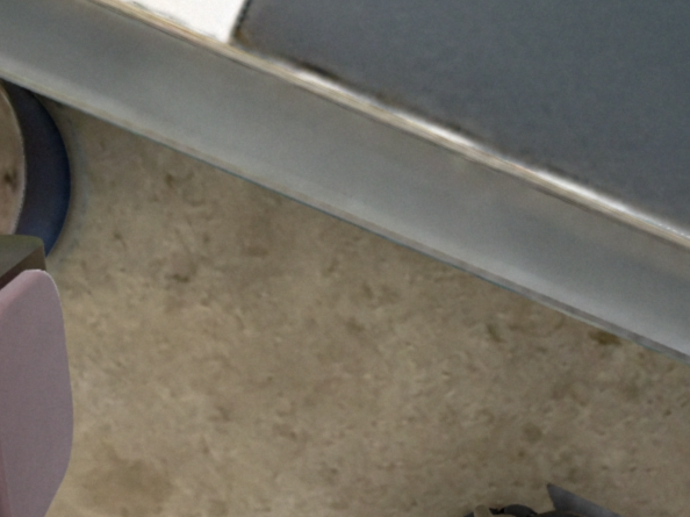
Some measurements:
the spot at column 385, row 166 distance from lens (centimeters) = 21.1
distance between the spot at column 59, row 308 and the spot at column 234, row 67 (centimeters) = 11.3
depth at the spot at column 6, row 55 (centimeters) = 20.9
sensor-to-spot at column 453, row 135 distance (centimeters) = 18.9
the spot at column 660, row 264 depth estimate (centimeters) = 21.3
